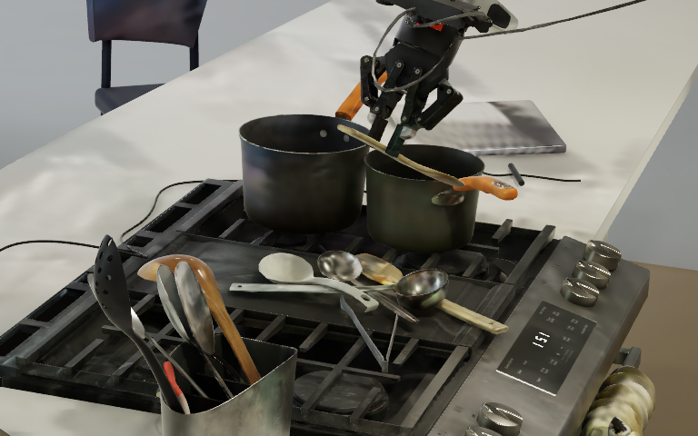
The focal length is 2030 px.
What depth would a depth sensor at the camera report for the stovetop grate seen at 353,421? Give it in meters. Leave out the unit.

2.31

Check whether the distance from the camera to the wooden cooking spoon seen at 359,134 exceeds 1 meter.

Yes

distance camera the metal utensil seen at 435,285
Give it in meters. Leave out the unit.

2.64

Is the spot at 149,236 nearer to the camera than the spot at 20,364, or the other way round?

spot at 20,364

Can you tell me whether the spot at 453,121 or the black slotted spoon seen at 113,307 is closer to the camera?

black slotted spoon seen at 113,307

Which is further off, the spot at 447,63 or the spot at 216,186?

spot at 216,186

